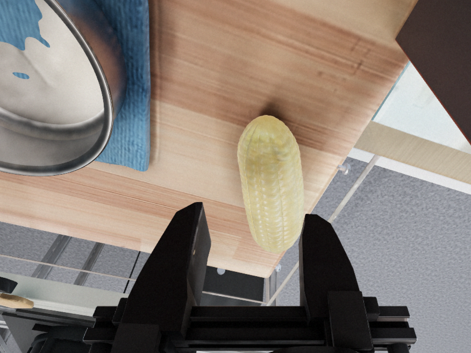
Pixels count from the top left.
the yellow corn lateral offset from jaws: 0.006 m to the right
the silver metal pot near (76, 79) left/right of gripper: left
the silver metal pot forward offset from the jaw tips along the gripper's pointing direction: 0.049 m
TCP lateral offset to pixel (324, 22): 0.028 m to the right
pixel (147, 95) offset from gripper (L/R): 0.052 m to the left
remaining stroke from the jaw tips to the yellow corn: 0.020 m
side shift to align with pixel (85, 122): 0.086 m to the left
